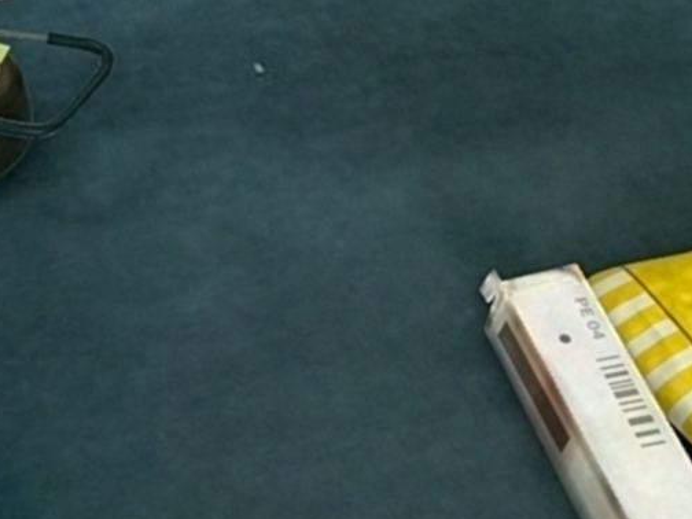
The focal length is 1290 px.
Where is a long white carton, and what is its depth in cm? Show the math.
Location: (618, 508)
Edge pixels: (563, 483), (667, 422)
Span in the image = sqrt((667 - 563)^2 + (483 - 422)^2) = 121 px
Real span: about 5.5 cm
Depth = focal length * real span / span in the image = 1290 * 5.5 / 121 = 58.6 cm
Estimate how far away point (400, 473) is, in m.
0.599
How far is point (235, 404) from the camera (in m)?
0.619
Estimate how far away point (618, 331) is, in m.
0.653
